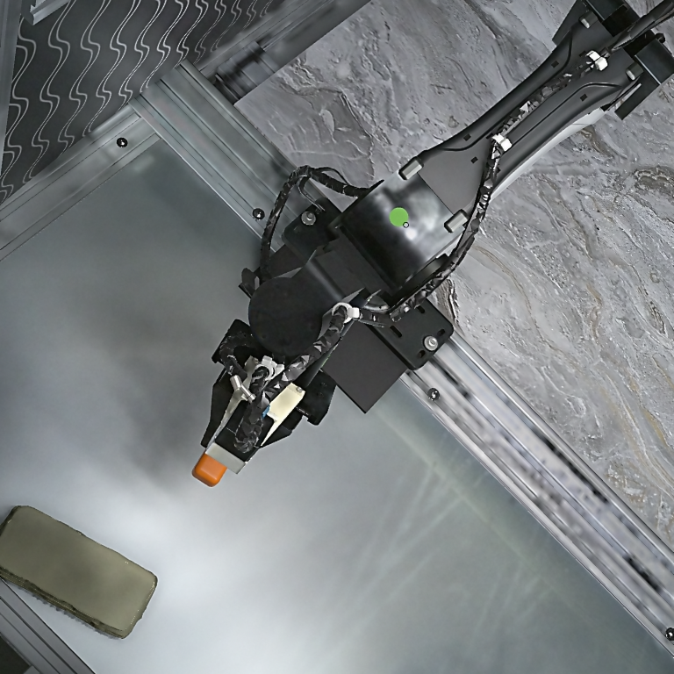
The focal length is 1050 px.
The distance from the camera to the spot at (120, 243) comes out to 102.1 cm.
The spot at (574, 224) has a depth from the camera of 121.9 cm.
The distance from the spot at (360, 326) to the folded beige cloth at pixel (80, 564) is 36.8 cm.
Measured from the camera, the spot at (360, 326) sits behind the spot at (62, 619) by 18.1 cm.
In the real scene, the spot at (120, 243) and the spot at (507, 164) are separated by 41.8 cm, point to point.
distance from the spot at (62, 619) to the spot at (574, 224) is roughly 71.1 cm
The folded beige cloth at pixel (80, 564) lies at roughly 88.3 cm from the camera.
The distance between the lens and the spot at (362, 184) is 114.0 cm.
